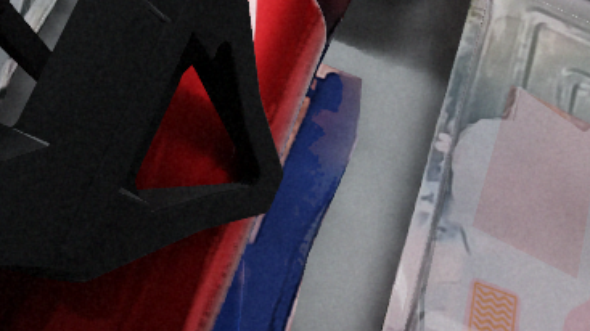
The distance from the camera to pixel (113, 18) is 6.9 cm.
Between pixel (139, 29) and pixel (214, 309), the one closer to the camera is pixel (139, 29).
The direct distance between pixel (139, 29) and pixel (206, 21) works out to 1.4 cm.
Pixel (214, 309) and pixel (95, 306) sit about 4.0 cm from each other.
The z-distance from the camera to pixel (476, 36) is 29.8 cm.
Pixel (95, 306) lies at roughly 11.1 cm from the camera.
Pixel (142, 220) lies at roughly 7.9 cm from the camera.
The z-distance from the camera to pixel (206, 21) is 7.8 cm.
